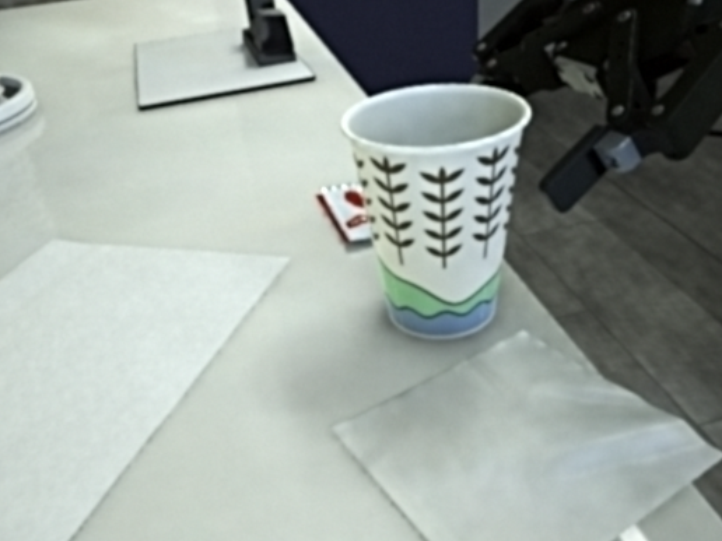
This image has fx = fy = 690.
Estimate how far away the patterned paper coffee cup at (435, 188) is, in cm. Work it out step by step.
Real size ≈ 13.4 cm
Edges: (435, 85), (435, 337)
Size in the image = 337 - 85 = 252 px
Depth = focal length × real size / size in the image = 690 × 13.4 / 252 = 36.7 cm
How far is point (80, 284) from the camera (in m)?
0.452
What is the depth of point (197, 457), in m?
0.316
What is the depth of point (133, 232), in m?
0.512
